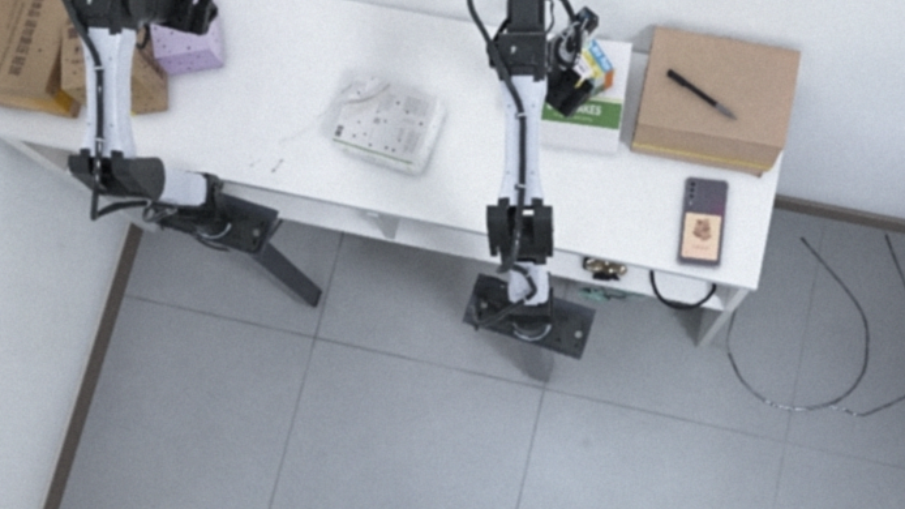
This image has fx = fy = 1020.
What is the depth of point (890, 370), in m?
2.47
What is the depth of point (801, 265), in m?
2.53
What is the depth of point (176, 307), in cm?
262.9
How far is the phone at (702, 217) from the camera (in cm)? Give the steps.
Physical size ≈ 16.7 cm
Endpoints: (697, 267), (707, 178)
Apparent size = √((707 - 697)² + (267 - 178)²) = 90 px
Distance = focal length · physical size / apparent size = 1020 · 16.7 / 90 = 189.3 cm
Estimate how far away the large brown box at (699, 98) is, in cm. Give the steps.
Physical size ≈ 25.6 cm
Endpoints: (641, 87), (790, 116)
Apparent size = √((790 - 641)² + (116 - 87)²) = 152 px
Distance = focal length · physical size / apparent size = 1020 · 25.6 / 152 = 171.8 cm
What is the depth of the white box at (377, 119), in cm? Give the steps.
Physical size ≈ 17.7 cm
Endpoints: (343, 108), (435, 138)
Apparent size = √((435 - 343)² + (138 - 108)²) = 97 px
Distance = focal length · physical size / apparent size = 1020 · 17.7 / 97 = 186.1 cm
